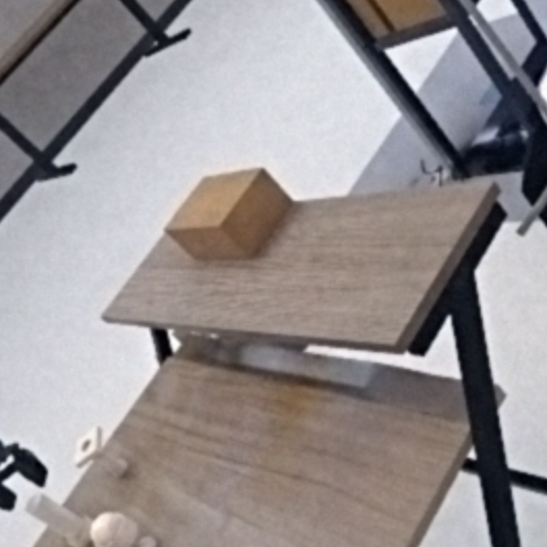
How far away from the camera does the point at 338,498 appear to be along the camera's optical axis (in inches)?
31.61

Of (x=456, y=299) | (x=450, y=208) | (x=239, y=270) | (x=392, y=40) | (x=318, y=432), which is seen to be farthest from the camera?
(x=392, y=40)

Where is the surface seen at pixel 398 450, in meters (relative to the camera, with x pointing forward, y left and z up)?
(0.793, -0.125, -0.176)

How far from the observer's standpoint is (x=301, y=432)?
91.6 cm

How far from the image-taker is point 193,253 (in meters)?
1.086

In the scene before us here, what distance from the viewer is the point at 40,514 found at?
1024 millimetres

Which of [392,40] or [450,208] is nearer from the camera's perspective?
[450,208]

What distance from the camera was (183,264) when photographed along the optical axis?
112.8cm

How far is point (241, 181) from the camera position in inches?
39.60

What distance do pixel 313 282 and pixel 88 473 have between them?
54.2 centimetres

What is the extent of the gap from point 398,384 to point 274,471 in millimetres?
173

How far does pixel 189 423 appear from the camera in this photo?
109.1 cm

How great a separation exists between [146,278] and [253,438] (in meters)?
0.332

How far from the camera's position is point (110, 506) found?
108.1cm

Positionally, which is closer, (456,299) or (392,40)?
(456,299)

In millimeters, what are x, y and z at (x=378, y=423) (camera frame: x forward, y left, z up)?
(840, -111, -158)

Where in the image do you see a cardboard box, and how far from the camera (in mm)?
(243,226), 977 mm

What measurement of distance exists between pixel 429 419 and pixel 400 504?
0.308 ft
